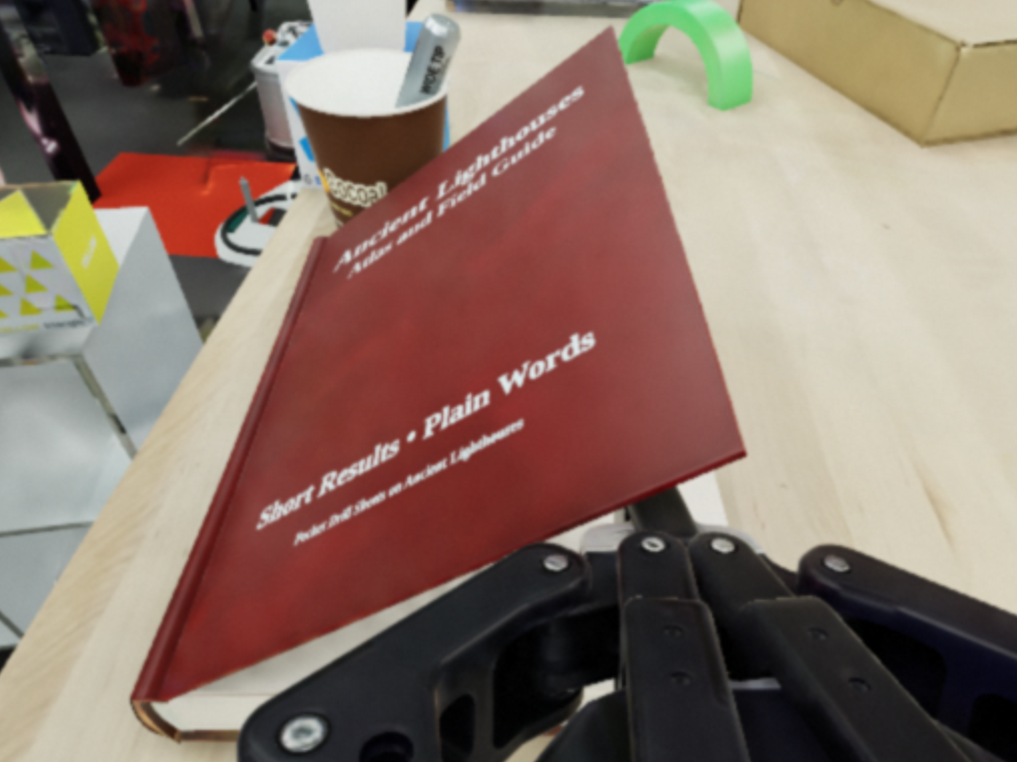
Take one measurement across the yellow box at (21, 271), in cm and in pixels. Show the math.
Actual span ≈ 16.2 cm
Opposite edges: (11, 184), (29, 332)
Apparent span = sqrt((29 - 11)^2 + (332 - 184)^2) = 149 px
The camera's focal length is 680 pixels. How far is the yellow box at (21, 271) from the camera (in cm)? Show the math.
Distance from the camera = focal length * actual span / apparent span = 680 * 16.2 / 149 = 73.9 cm
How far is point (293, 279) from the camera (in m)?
0.411
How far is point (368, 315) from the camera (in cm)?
27.4
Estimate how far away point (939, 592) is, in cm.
10.8
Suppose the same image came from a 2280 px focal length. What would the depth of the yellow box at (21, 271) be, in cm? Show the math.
Distance from the camera = focal length * actual span / apparent span = 2280 * 16.2 / 149 = 247.9 cm
